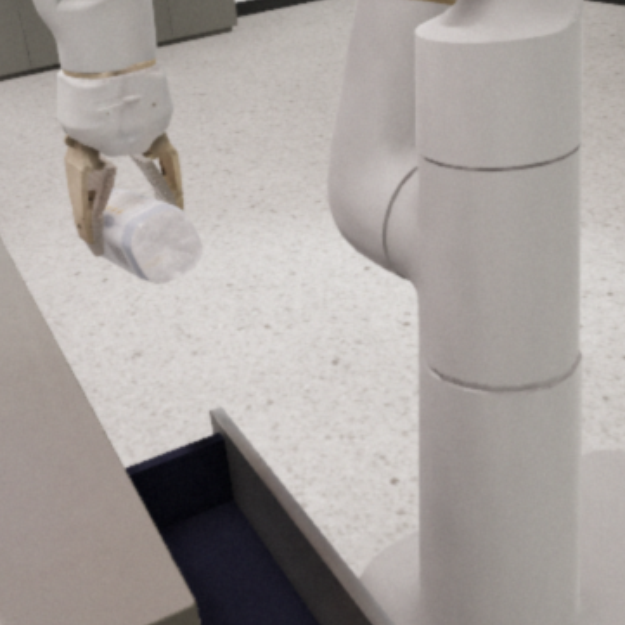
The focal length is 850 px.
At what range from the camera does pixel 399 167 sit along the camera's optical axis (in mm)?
843

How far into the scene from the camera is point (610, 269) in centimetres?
231.4

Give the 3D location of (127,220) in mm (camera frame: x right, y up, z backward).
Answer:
(-153, 76, -689)

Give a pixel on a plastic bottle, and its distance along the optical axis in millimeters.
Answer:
(153, 231), 678 millimeters

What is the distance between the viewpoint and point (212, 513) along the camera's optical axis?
1104mm

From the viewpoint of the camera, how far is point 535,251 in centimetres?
74.3

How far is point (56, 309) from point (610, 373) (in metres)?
1.44

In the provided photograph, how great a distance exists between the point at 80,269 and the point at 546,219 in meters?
2.04

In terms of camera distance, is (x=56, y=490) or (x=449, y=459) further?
(x=449, y=459)

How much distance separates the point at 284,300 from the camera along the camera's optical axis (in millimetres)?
2298

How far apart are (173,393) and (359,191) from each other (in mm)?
1200

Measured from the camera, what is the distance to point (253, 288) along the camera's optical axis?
2370 millimetres

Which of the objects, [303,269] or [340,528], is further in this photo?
[303,269]

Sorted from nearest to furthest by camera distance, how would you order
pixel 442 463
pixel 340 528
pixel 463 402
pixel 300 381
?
pixel 463 402, pixel 442 463, pixel 340 528, pixel 300 381

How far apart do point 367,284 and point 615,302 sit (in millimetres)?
618

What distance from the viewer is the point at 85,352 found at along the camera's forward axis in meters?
2.14

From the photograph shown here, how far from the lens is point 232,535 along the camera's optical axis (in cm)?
106.8

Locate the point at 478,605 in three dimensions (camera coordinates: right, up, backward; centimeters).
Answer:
(17.3, -30.8, -93.6)
